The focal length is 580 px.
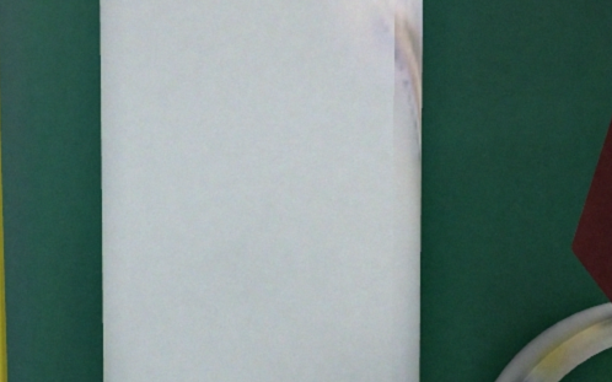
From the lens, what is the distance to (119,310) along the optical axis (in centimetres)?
10.9

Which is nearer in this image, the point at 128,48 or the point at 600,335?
the point at 128,48

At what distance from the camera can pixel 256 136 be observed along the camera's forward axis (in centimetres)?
10.9

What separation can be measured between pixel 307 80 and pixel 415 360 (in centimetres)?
5.9

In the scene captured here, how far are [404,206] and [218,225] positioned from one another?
3.6 centimetres

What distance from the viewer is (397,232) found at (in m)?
0.111

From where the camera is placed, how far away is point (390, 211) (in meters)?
0.111

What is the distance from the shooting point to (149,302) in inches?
4.27

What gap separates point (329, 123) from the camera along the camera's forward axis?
11.0 centimetres

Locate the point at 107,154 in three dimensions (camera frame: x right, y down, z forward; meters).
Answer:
(-0.038, -0.007, 0.109)

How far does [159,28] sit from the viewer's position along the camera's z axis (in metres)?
0.107

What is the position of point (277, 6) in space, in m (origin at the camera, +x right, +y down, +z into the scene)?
(-0.005, -0.035, 0.109)

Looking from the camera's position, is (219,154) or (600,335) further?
(600,335)

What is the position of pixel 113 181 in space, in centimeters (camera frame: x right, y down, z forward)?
(-3.6, -0.2, 10.9)

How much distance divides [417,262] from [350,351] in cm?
2.2

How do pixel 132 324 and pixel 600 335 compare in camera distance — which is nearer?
pixel 132 324

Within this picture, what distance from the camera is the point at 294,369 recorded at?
110 millimetres

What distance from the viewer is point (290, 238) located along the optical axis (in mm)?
110
